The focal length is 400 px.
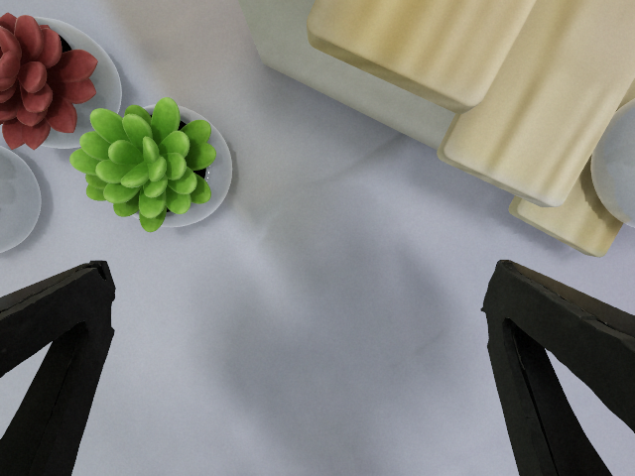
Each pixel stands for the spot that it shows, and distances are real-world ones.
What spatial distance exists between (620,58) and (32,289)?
0.19 m

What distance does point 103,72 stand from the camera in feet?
0.68

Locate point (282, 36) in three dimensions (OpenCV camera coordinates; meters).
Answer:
(-0.015, -0.088, 0.176)

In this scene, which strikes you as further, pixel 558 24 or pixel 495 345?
pixel 558 24

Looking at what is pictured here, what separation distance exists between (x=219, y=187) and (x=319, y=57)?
8.0cm

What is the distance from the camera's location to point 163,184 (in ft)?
0.57

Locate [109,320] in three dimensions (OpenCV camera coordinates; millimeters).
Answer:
(-49, 19, 95)

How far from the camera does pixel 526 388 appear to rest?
8.1 cm

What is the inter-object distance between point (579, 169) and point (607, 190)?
0.04 metres

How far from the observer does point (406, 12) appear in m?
0.10

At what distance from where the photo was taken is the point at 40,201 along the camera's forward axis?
22.8 cm

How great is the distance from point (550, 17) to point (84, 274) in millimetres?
167

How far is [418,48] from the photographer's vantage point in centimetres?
10.1

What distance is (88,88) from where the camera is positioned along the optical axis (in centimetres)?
19.1

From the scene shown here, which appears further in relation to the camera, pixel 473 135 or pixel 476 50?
pixel 473 135

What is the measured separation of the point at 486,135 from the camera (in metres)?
0.15

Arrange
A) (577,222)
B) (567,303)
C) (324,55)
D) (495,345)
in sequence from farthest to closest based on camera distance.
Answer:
(577,222) → (324,55) → (495,345) → (567,303)
